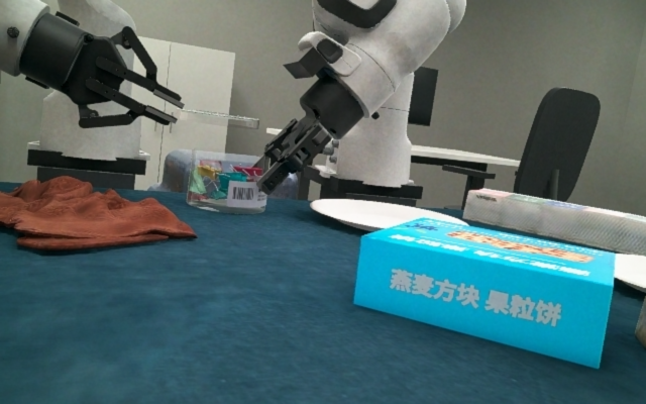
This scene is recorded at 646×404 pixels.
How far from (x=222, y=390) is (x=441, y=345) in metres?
0.151

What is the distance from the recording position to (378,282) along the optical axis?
417 millimetres

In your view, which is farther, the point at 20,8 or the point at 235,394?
the point at 20,8

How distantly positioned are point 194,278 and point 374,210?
0.444 metres

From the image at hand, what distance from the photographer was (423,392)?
300mm

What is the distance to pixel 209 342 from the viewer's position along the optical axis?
32.5 cm

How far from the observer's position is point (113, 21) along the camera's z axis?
2.985ft

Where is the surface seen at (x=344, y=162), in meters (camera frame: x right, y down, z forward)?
(0.040, -0.073, 1.101)

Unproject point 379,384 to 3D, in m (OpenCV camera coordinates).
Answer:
(0.028, 0.092, 0.302)

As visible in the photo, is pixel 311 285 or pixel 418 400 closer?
pixel 418 400

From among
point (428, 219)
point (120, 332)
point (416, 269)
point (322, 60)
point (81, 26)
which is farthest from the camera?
point (81, 26)

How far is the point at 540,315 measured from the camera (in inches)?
14.72

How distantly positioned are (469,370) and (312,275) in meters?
0.182

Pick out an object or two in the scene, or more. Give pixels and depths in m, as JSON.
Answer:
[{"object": "brown cloth", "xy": [35, 212], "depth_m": 0.519}, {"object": "blue cookie box", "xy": [513, 300], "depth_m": 0.380}]

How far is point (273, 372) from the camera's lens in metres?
0.300

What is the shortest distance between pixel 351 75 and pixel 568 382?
0.485 m

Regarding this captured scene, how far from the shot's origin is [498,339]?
0.386 meters

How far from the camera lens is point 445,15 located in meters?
0.759
